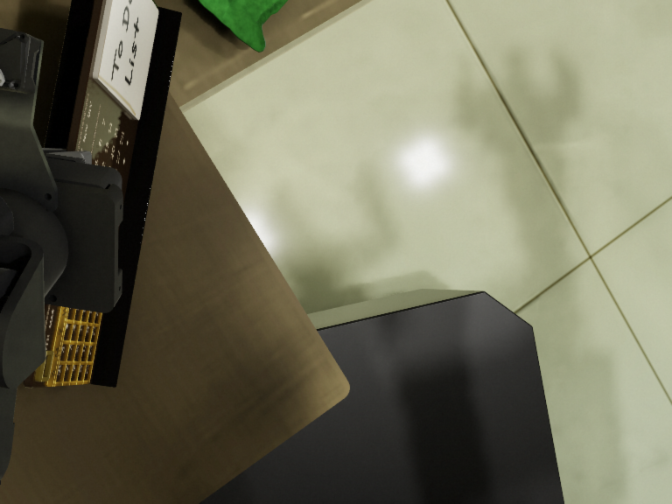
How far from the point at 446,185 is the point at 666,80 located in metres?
0.456

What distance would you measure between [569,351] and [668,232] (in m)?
0.280

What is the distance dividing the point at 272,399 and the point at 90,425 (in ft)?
0.431

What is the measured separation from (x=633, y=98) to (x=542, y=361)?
18.75 inches

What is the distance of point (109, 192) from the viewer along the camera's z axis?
1.613ft

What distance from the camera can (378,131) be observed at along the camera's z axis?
5.348ft

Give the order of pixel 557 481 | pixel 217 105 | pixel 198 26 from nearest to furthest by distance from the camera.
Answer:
pixel 198 26
pixel 557 481
pixel 217 105

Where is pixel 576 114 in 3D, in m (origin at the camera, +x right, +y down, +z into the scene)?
(0.399, -0.229, 1.745)

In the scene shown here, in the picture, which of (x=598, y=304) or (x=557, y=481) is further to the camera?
(x=598, y=304)

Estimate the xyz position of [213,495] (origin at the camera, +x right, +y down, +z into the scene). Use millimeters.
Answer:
(-149, 296, 1276)

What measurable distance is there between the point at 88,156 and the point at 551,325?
4.118 ft

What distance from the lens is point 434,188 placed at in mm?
1659

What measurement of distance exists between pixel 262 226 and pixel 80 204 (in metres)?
1.075

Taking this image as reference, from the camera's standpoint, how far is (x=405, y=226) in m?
1.642

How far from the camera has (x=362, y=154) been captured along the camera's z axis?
162.1cm

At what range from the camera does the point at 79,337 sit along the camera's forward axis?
63.3cm

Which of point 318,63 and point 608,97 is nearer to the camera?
point 318,63

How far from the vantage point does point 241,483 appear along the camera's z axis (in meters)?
1.288

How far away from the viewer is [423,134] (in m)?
1.655

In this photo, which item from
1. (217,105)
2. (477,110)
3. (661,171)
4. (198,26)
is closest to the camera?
(198,26)

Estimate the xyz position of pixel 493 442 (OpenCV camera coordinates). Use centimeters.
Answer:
(21.1, 25.4, 140.0)

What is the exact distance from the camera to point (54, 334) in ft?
1.918

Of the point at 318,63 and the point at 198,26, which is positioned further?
the point at 318,63
